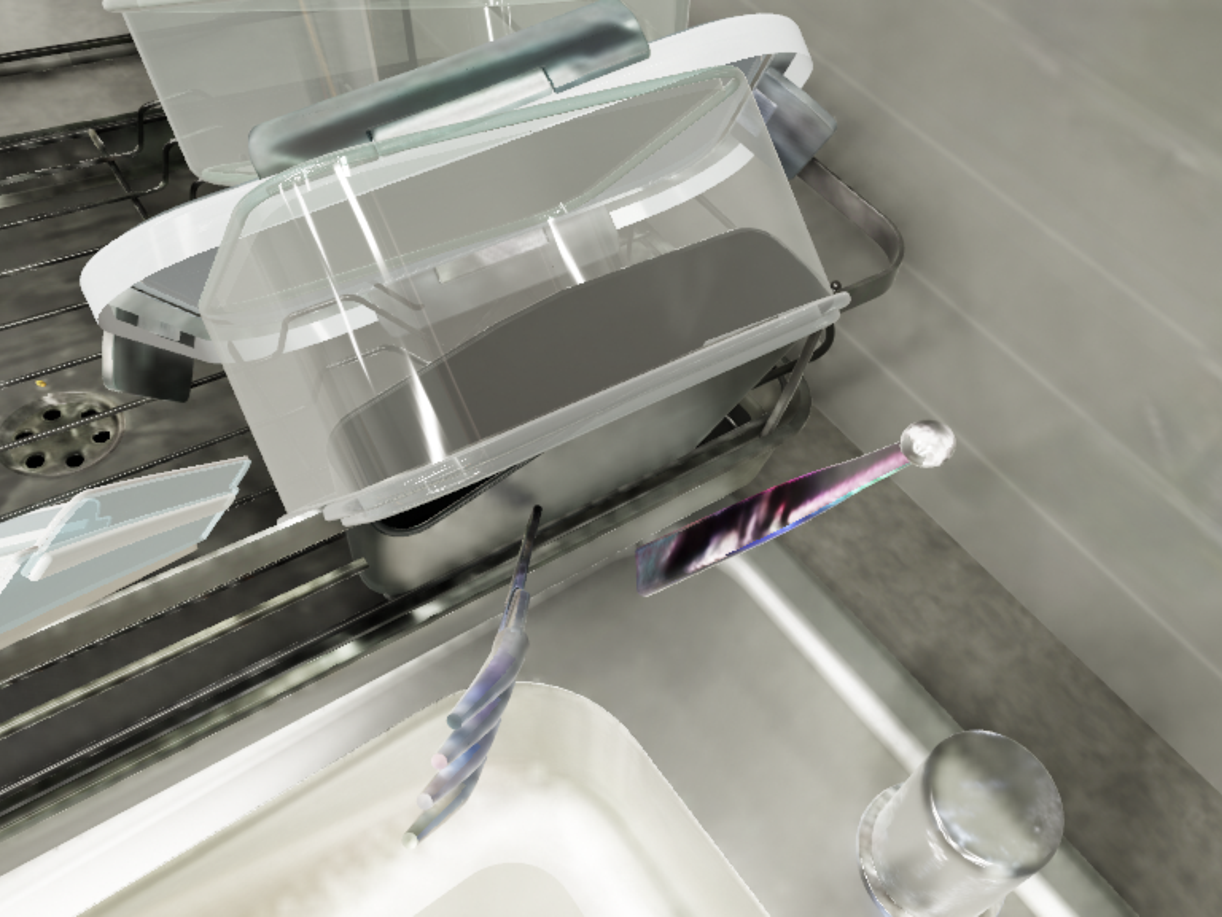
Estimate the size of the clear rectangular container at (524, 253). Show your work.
Actual span ≈ 15.0 cm
Edge pixels: (232, 385), (781, 166)
Apparent span = √((781 − 232)² + (385 − 166)²) = 591 px
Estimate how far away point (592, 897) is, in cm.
40.9
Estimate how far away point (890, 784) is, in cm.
33.4
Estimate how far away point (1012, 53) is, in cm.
29.6
